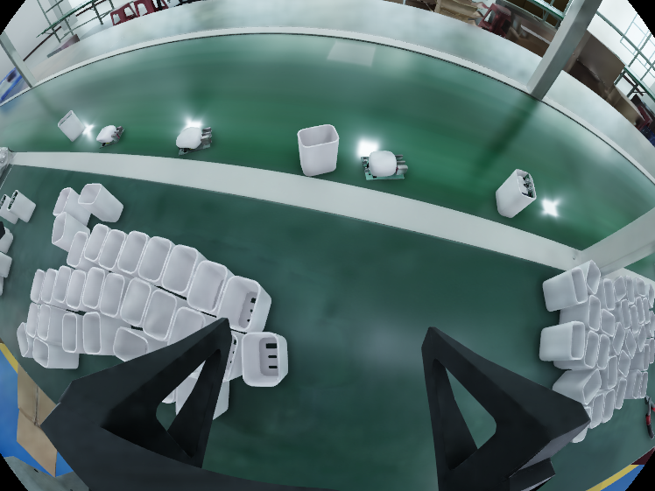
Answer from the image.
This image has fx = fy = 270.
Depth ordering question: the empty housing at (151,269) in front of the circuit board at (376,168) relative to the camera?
Yes.
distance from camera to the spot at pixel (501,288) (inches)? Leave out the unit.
10.4
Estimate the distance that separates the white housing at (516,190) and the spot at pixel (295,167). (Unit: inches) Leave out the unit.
10.9
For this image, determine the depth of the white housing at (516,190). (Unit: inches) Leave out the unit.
10.5
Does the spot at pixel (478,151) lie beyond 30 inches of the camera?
No.
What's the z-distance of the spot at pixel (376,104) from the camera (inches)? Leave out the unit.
14.6
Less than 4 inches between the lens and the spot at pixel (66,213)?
No.
